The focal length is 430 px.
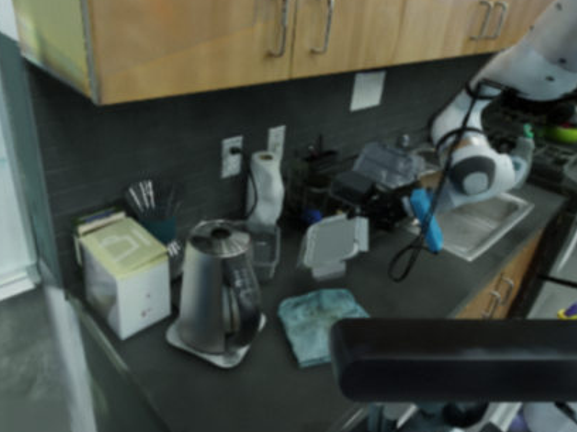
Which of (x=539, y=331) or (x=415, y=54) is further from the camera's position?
(x=415, y=54)

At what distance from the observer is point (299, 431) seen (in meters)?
0.744

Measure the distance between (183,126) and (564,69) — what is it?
75.8 centimetres

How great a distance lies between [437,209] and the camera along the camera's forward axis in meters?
0.913

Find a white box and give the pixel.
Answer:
(127, 294)

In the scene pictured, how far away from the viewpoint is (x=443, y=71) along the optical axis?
1824mm

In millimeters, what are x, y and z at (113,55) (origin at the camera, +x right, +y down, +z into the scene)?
(-218, -201, 519)

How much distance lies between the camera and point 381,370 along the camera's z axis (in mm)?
234

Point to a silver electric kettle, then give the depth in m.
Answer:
[222, 266], 0.743 m

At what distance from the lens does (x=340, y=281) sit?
3.562ft

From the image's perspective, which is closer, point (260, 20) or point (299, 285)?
point (260, 20)

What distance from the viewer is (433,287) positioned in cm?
110.5

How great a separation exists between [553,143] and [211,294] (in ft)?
5.926

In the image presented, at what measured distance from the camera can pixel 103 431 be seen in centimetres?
117.9

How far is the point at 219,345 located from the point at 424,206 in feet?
1.565

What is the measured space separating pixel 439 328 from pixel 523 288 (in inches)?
74.89

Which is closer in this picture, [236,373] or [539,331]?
[539,331]

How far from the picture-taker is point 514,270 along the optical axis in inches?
63.18

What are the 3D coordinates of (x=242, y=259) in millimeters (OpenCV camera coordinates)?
(-79, 73, 745)

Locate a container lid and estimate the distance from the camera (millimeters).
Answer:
(333, 253), 909 millimeters
